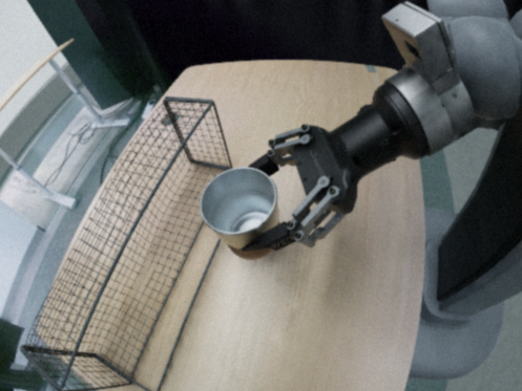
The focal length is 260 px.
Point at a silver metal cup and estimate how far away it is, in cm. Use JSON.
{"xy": [251, 201], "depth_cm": 30.9}
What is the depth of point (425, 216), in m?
0.670
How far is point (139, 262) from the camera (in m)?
0.378
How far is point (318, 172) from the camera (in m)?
0.209
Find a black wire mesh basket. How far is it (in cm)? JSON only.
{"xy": [220, 166], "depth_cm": 42.6}
